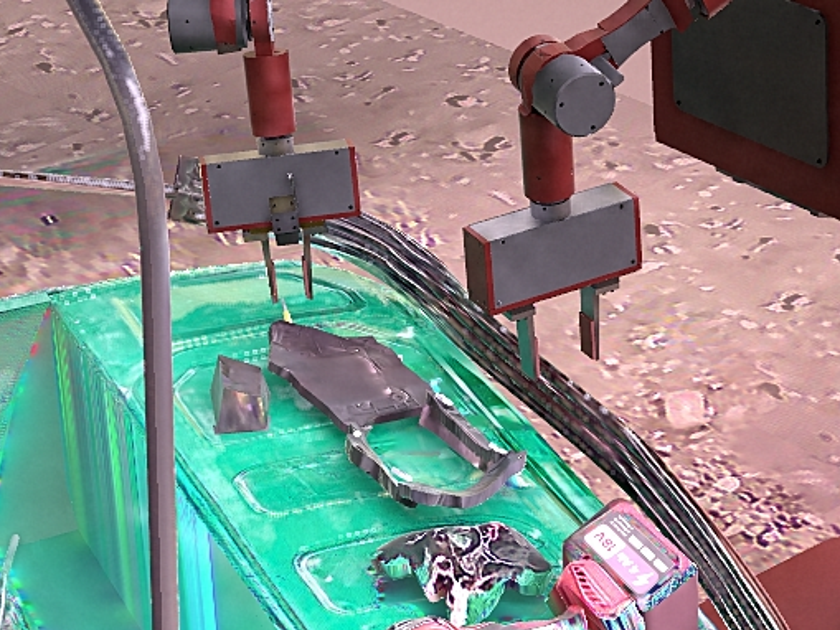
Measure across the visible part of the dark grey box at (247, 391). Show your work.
True span ≈ 6.0 cm
Edges: (211, 395), (270, 390)
Span in pixels = sqrt((270 - 211)^2 + (395 - 390)^2) = 59 px
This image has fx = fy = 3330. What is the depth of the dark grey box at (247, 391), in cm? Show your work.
Distance from the camera = focal length * true span / span in pixels = 3330 * 6.0 / 59 = 338.6 cm
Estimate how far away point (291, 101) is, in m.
3.420
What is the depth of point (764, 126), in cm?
338.8
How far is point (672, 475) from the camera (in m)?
3.188
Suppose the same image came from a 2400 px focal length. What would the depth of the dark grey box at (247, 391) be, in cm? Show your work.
Distance from the camera = focal length * true span / span in pixels = 2400 * 6.0 / 59 = 244.1 cm
